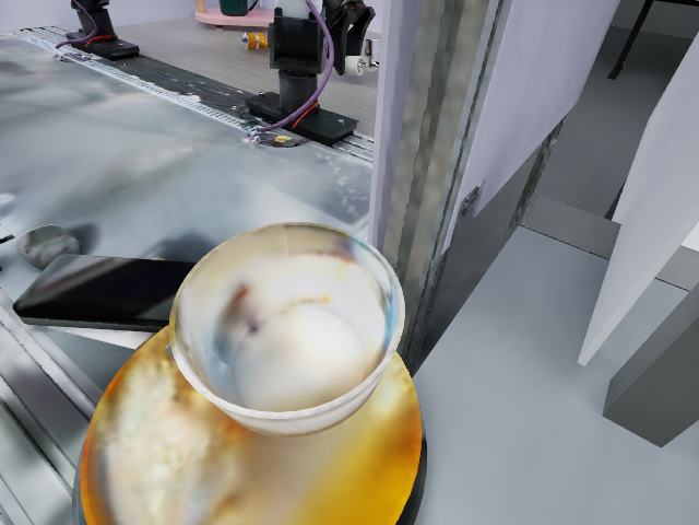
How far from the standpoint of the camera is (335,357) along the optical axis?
28.3 cm

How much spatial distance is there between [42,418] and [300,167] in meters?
0.41

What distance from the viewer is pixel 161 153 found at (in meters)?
0.57

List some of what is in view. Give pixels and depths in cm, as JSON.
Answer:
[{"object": "water faucet", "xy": [372, 55], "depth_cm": 81.2}, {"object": "white container", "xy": [324, 348], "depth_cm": 28.7}, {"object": "phone", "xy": [152, 283], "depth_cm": 34.5}]

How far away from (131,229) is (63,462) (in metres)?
0.25

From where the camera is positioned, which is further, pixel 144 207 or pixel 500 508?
pixel 144 207

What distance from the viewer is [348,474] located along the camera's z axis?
0.23m

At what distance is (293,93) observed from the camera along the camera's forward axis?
614 millimetres

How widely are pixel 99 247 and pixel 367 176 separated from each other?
339 mm

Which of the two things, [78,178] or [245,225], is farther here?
[78,178]

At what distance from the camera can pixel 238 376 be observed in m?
0.27

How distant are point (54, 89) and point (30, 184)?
0.36 meters

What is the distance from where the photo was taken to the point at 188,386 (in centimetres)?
27.1

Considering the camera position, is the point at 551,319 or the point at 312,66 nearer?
the point at 551,319

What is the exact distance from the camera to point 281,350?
11.24 inches

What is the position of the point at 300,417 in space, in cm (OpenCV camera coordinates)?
(-2.3, 7.2, 18.3)

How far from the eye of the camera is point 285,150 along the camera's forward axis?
60.1 centimetres

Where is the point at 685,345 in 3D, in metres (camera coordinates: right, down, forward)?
(0.200, 0.049, 0.233)
